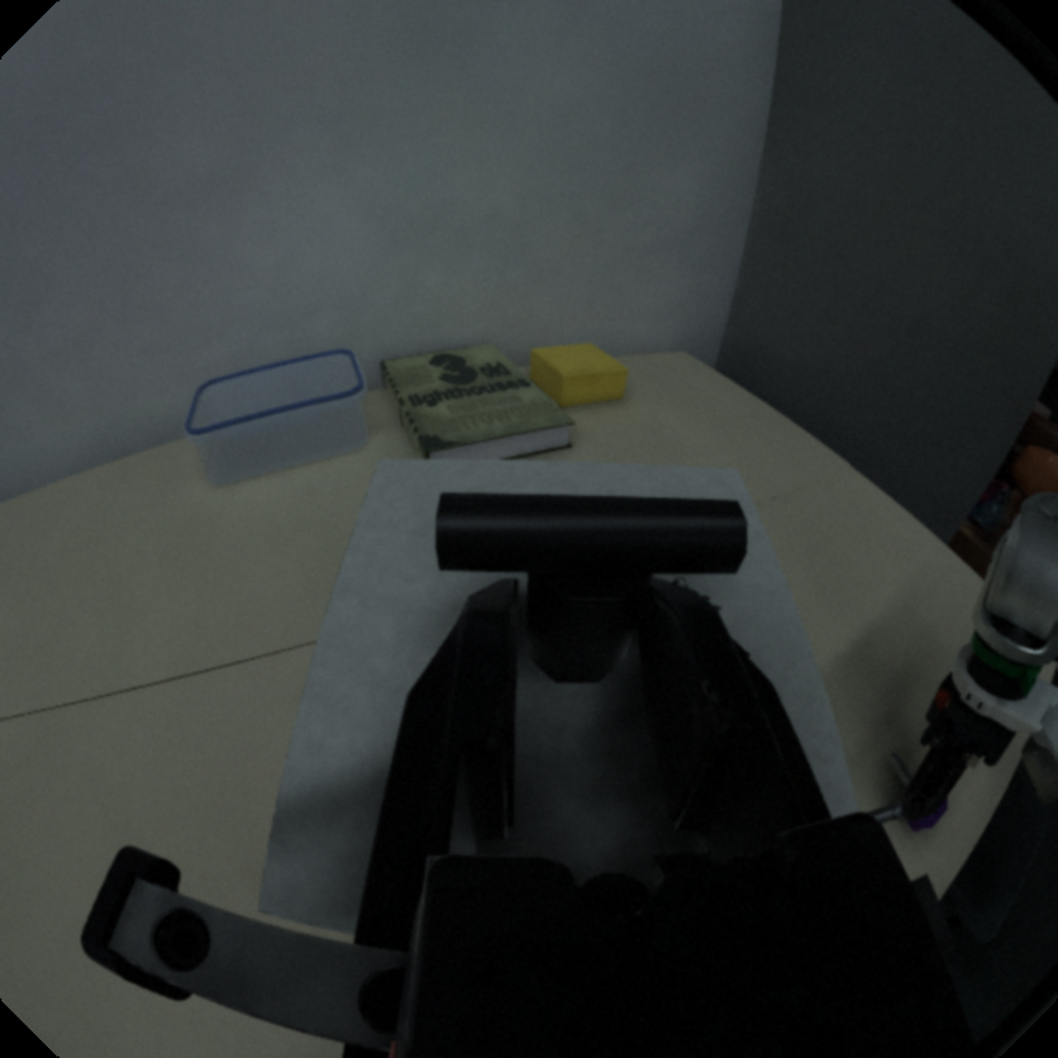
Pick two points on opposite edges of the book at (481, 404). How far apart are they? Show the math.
Real span ≈ 17.3 cm
Edge pixels: (398, 416), (546, 395)
Span in pixels = sqrt((546 - 398)^2 + (416 - 395)^2) = 149 px
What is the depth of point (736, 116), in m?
0.551
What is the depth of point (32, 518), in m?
0.394
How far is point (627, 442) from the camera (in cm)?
55.4
